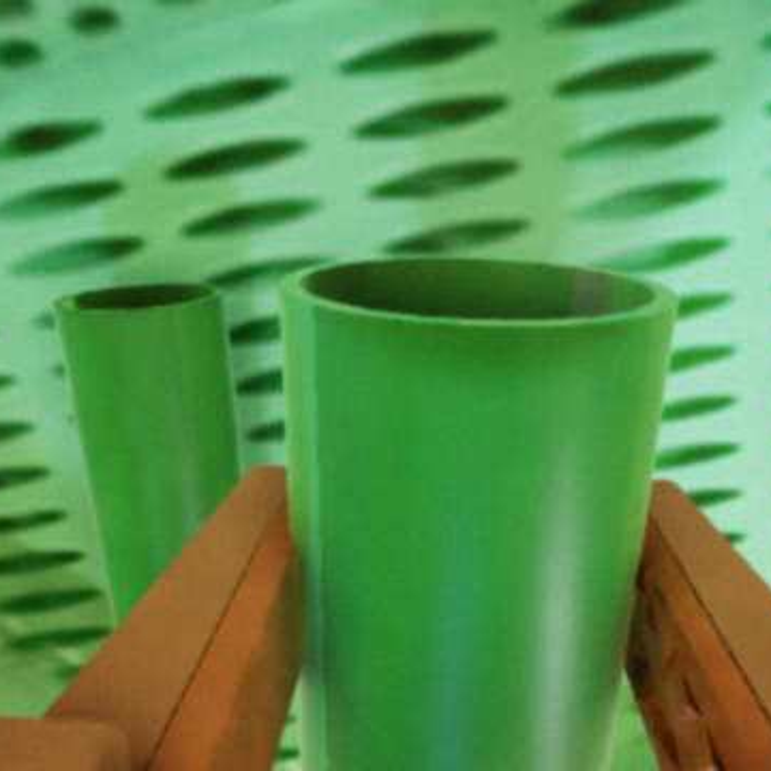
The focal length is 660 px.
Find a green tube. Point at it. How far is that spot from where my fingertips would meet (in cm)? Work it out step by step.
Where the fingertips would meet: pixel (459, 535), depth ≈ 6.6 cm
Green tube: pixel (487, 459), depth ≈ 4.0 cm
Ahead = object depth - fingertip depth = 4.0 - 6.6 = -2.6 cm
Right of the fingertips ≈ 0.0 cm
Down from the fingertips ≈ -1.1 cm
Total distance = sqrt(ahead^2 + right^2 + down^2) = sqrt((-2.6)^2 + 0.0^2 + (-1.1)^2) = 2.8 cm
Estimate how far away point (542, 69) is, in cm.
12.6
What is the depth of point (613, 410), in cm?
4.2
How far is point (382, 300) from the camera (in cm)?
6.4
